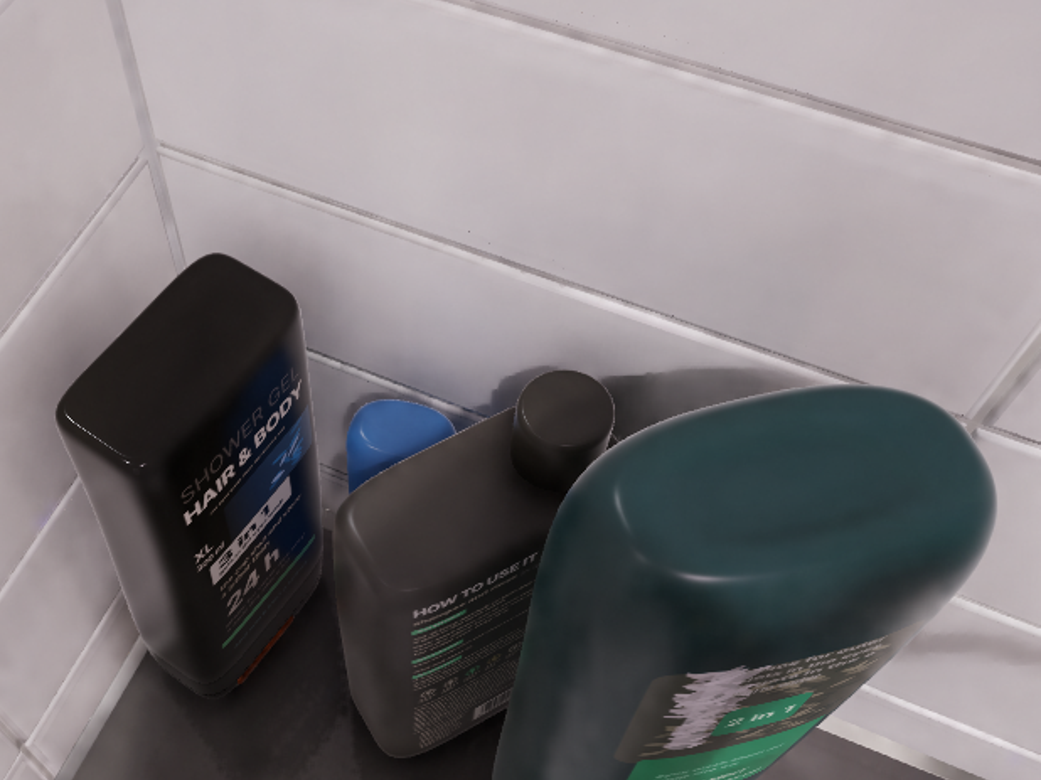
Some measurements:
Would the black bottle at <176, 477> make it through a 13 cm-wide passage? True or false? True
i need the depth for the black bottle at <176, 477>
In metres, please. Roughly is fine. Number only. 0.29
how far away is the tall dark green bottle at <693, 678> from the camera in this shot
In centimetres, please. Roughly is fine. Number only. 21
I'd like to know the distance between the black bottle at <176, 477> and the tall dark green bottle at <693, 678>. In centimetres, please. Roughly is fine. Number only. 14
